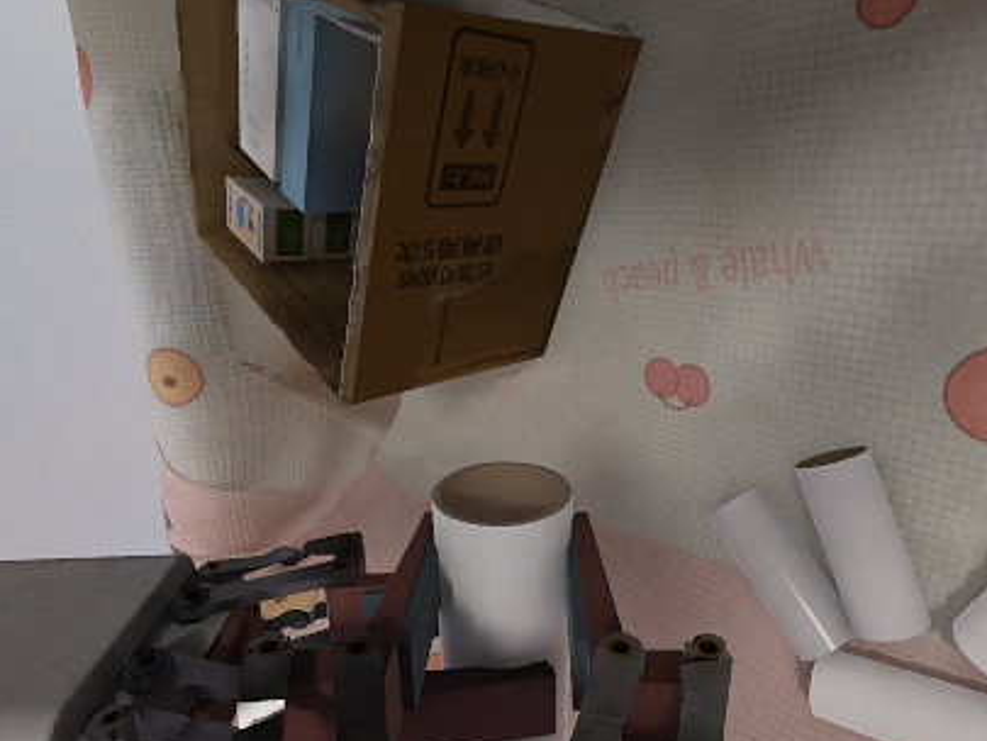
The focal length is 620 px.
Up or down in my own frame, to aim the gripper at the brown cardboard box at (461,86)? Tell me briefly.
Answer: Move up.
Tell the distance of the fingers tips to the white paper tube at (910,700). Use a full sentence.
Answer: The separation between the fingertips and the white paper tube at (910,700) measures 272 mm.
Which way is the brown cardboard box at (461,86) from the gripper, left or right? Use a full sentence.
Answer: Compared with the jaws, the brown cardboard box at (461,86) is off to the left.
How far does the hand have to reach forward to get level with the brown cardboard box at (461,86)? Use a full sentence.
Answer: Along where the gripper points, the separation between its tips and the brown cardboard box at (461,86) is 198 mm.
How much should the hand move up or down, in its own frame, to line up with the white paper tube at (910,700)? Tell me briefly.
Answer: Go 151 mm down.
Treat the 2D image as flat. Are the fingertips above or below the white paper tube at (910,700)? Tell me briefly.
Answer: The fingertips appear above the white paper tube at (910,700) in the 2D image.
